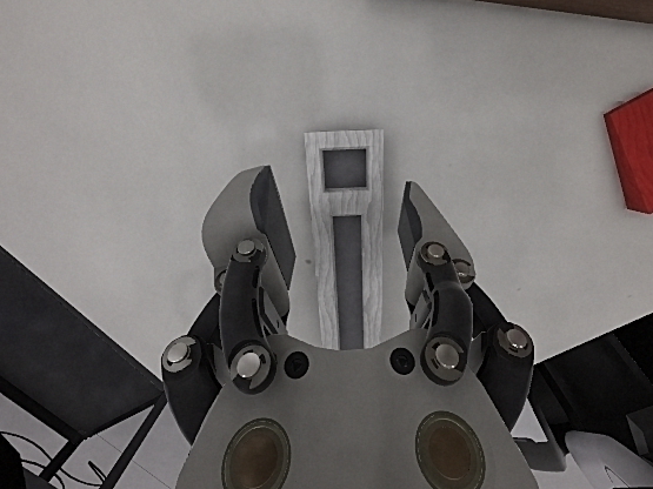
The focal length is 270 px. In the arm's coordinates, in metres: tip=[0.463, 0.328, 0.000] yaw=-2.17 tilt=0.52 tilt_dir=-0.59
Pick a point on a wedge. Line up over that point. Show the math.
Wedge: at (637, 151)
Going straight down, the gripper lands at: (341, 179)
Gap right in the picture ≈ 0.172 m
Gap up in the picture ≈ 0.009 m
Picture right, in the arm's axes = (cos(yaw), sin(yaw)) = (cos(-2.17), sin(-2.17)) = (-0.564, -0.826)
Picture up, in the arm's axes = (-sin(yaw), cos(yaw)) = (0.826, -0.564)
Move = gap right * picture right + gap up * picture up = 0.172 * (-0.564, -0.826) + 0.009 * (0.826, -0.564) = (-0.090, -0.147) m
New position = tip + move = (0.463, 0.328) + (-0.090, -0.147) = (0.373, 0.181) m
Length of the move = sqrt((-0.090)^2 + (-0.147)^2) = 0.172 m
Already lined up (within 0.02 m)? 0.172 >= 0.02, so no
